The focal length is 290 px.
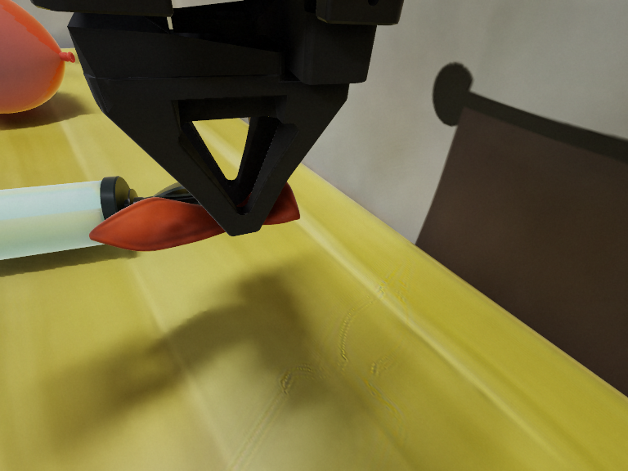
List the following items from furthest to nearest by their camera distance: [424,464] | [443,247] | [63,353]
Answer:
[443,247]
[63,353]
[424,464]

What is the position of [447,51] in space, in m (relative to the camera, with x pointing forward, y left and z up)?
(0.175, -0.080, 0.111)

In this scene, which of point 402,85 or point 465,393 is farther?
point 402,85

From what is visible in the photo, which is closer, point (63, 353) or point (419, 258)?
point (63, 353)

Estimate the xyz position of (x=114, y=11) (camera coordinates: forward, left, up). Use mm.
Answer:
(43, 30, 33)

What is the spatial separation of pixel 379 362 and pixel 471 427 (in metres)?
0.059

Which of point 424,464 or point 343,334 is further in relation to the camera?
point 343,334

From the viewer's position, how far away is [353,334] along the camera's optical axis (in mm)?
199

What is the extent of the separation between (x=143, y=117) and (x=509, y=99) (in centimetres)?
18.4

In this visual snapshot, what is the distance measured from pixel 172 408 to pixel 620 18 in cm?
27.9

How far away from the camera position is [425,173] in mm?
232

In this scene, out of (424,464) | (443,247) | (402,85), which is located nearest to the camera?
(424,464)

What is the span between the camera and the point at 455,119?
0.191 meters

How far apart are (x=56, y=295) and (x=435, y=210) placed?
0.286 metres

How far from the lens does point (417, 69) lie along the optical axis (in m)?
0.195

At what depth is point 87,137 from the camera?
13.62 inches

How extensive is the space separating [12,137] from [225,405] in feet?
1.296

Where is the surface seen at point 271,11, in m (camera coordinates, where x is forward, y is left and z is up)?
(0.083, 0.012, 0.064)

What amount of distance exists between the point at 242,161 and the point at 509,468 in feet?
0.691

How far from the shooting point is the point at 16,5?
32.0 cm

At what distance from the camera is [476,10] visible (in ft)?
0.510

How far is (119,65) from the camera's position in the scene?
0.207ft

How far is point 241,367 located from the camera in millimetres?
176
